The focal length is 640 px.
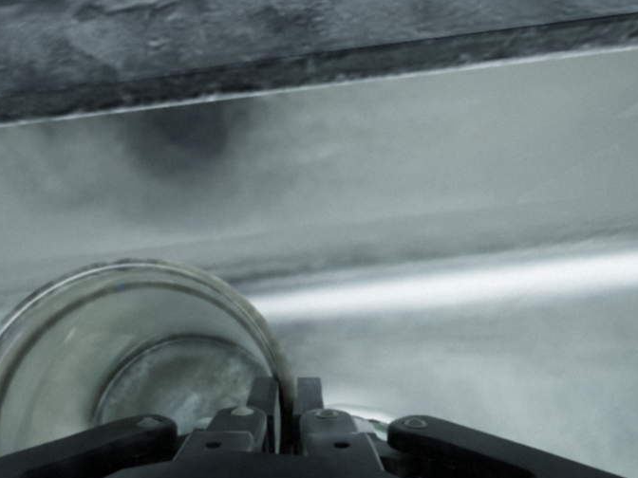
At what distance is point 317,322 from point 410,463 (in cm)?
15.2

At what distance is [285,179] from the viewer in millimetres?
221

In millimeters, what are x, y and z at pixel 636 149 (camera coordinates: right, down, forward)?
(111, -31, 226)

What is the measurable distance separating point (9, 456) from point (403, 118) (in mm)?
137

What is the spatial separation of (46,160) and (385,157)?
0.109 meters

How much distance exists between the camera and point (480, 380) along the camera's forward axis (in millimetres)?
271

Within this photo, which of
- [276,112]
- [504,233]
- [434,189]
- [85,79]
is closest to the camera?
[85,79]

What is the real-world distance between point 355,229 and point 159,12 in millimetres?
122

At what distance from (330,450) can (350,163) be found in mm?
123

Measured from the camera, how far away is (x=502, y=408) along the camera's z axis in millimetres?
267

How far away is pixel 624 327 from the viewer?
0.275m

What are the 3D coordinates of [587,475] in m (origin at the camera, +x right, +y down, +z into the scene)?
(0.045, 0.040, 0.110)

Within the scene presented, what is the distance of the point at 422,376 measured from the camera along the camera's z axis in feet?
0.897

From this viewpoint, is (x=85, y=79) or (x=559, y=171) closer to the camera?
(x=85, y=79)

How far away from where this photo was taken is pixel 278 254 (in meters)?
0.273

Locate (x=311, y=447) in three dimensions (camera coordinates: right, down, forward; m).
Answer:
(-0.001, 0.036, 0.112)

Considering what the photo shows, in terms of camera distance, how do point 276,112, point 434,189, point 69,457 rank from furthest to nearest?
point 434,189
point 276,112
point 69,457

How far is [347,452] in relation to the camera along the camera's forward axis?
0.108 meters

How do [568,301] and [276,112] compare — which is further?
[568,301]

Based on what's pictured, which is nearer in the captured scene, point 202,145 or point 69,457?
point 69,457

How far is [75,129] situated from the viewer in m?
0.183

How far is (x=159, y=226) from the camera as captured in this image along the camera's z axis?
0.243 meters

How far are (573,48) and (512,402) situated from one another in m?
0.154
